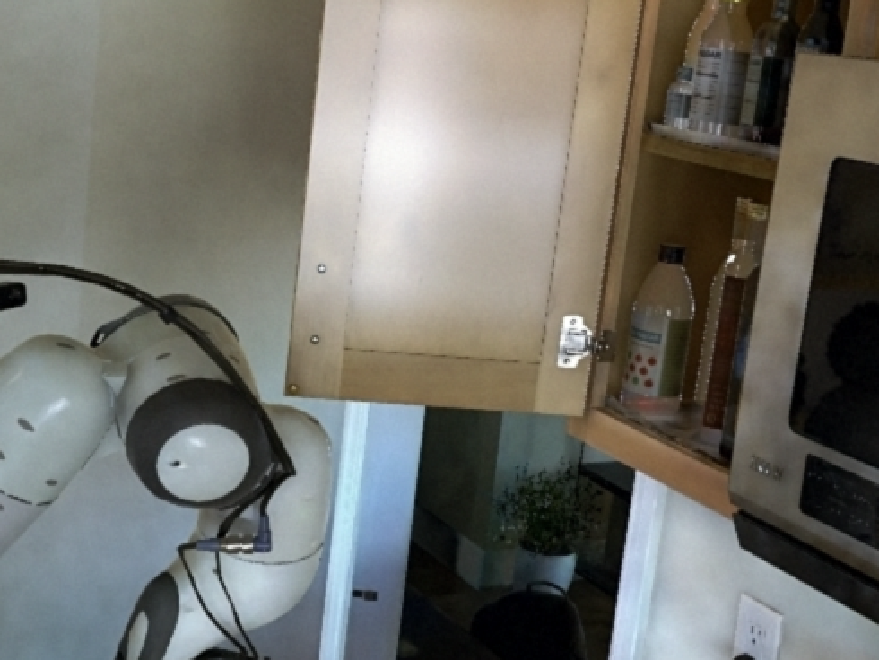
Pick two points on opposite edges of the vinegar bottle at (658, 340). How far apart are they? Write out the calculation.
Real size ≈ 16.8 cm
Edge pixels: (648, 414), (670, 263)
Apparent size = √((670 − 648)² + (414 − 263)²) = 153 px
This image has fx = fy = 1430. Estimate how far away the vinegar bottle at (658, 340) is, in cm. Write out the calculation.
Depth = focal length × real size / apparent size = 1430 × 16.8 / 153 = 157.0 cm
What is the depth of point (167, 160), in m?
2.500
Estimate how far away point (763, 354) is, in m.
1.197
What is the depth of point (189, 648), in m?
1.204
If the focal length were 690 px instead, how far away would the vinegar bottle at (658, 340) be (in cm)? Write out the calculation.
Depth = focal length × real size / apparent size = 690 × 16.8 / 153 = 75.8 cm
